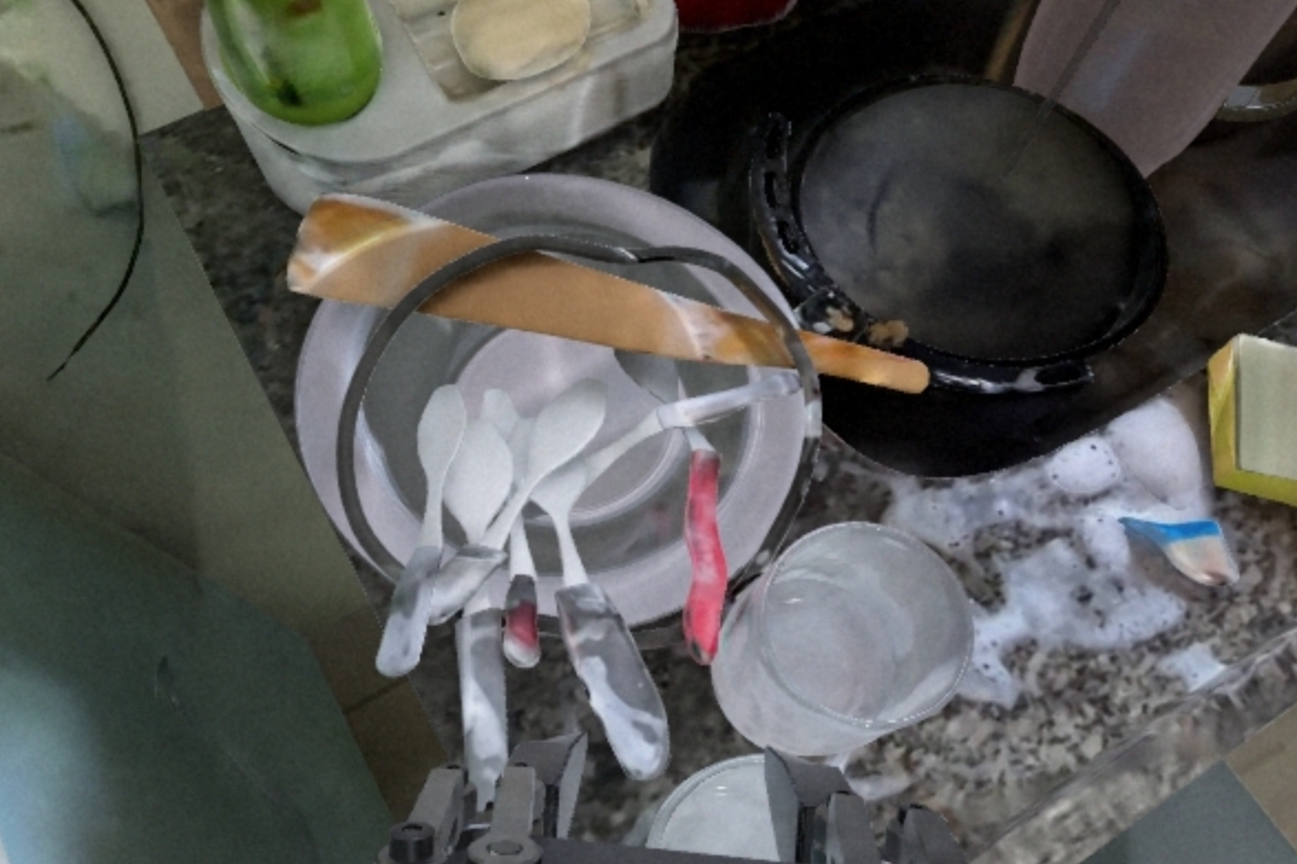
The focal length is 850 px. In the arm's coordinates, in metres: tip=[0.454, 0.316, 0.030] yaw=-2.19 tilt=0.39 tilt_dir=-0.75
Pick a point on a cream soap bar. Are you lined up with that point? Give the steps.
Cream soap bar: at (540, 29)
Spot straight below the gripper: (658, 767)
Gap right in the picture ≈ -0.080 m
Gap up in the picture ≈ 0.340 m
Picture right, in the arm's axes = (cos(yaw), sin(yaw)) = (cos(-2.19), sin(-2.19)) = (-0.580, -0.814)
Picture up, in the arm's axes = (-sin(yaw), cos(yaw)) = (0.814, -0.580)
Move = gap right * picture right + gap up * picture up = -0.080 * (-0.580, -0.814) + 0.340 * (0.814, -0.580) = (0.323, -0.132) m
Goal = tip + move = (0.454, 0.316) + (0.323, -0.132) = (0.777, 0.184) m
Length of the move = sqrt(0.323^2 + (-0.132)^2) = 0.349 m
Lined up (within 0.02 m)? 0.349 >= 0.02, so no
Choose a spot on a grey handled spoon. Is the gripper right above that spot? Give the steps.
Grey handled spoon: at (639, 736)
Spot straight below the gripper: (658, 767)
Gap right in the picture ≈ -0.007 m
Gap up in the picture ≈ 0.010 m
Picture right, in the arm's axes = (cos(yaw), sin(yaw)) = (cos(-2.19), sin(-2.19)) = (-0.580, -0.814)
Picture up, in the arm's axes = (-sin(yaw), cos(yaw)) = (0.814, -0.580)
Move = gap right * picture right + gap up * picture up = -0.007 * (-0.580, -0.814) + 0.010 * (0.814, -0.580) = (0.012, 0.000) m
Goal = tip + move = (0.454, 0.316) + (0.012, 0.000) = (0.466, 0.316) m
Length of the move = sqrt(0.012^2 + 0.000^2) = 0.012 m
Lined up (within 0.02 m)? 0.012 < 0.02, so yes
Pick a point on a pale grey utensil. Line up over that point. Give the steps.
Pale grey utensil: at (445, 427)
Spot straight below the gripper: (658, 767)
Gap right in the picture ≈ -0.104 m
Gap up in the picture ≈ 0.141 m
Picture right, in the arm's axes = (cos(yaw), sin(yaw)) = (cos(-2.19), sin(-2.19)) = (-0.580, -0.814)
Picture up, in the arm's axes = (-sin(yaw), cos(yaw)) = (0.814, -0.580)
Move = gap right * picture right + gap up * picture up = -0.104 * (-0.580, -0.814) + 0.141 * (0.814, -0.580) = (0.175, 0.003) m
Goal = tip + move = (0.454, 0.316) + (0.175, 0.003) = (0.629, 0.319) m
Length of the move = sqrt(0.175^2 + 0.003^2) = 0.175 m
Lined up before the move (within 0.02 m)? 0.175 >= 0.02, so no
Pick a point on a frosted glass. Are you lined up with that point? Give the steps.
Frosted glass: at (834, 602)
Spot straight below the gripper: (658, 767)
Gap right in the picture ≈ 0.068 m
Gap up in the picture ≈ 0.070 m
Picture right, in the arm's axes = (cos(yaw), sin(yaw)) = (cos(-2.19), sin(-2.19)) = (-0.580, -0.814)
Picture up, in the arm's axes = (-sin(yaw), cos(yaw)) = (0.814, -0.580)
Move = gap right * picture right + gap up * picture up = 0.068 * (-0.580, -0.814) + 0.070 * (0.814, -0.580) = (0.018, -0.096) m
Goal = tip + move = (0.454, 0.316) + (0.018, -0.096) = (0.472, 0.220) m
Length of the move = sqrt(0.018^2 + (-0.096)^2) = 0.098 m
Lined up (within 0.02 m)? 0.098 >= 0.02, so no
